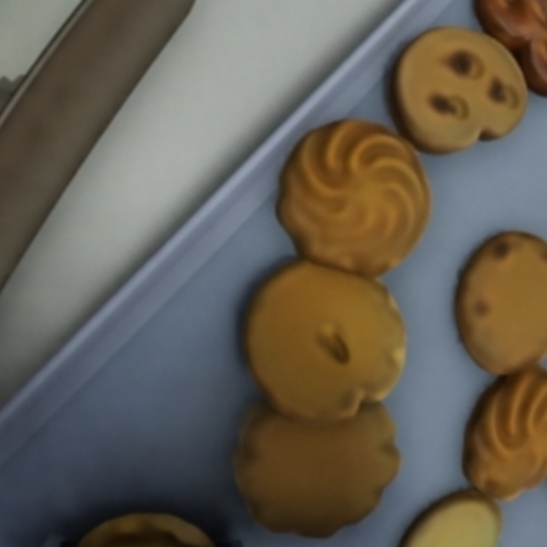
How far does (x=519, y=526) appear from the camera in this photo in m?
0.152

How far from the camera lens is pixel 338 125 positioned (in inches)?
4.96

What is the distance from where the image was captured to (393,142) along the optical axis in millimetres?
125

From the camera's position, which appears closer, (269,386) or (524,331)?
(269,386)

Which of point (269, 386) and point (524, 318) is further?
point (524, 318)

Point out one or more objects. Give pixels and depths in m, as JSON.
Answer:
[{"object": "light brown pretzel cookie", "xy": [471, 100], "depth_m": 0.134}, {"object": "golden-brown round cookie", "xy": [325, 320], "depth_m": 0.123}, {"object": "brown swirl cookie", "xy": [515, 420], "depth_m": 0.136}]

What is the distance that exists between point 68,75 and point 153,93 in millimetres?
47

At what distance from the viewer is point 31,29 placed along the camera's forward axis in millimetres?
119

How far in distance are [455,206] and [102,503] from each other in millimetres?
133

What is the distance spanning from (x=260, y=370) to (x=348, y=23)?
107 mm

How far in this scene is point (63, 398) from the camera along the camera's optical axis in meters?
0.123

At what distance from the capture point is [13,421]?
11.5cm

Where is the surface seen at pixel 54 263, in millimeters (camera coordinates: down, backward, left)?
(-2, -127, 60)

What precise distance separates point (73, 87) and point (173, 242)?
4.3cm

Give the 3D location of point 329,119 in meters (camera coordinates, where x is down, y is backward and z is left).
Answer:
(-0.042, -0.135, -0.016)

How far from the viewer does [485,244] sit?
0.142 metres

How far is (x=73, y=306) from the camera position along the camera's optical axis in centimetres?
12.8
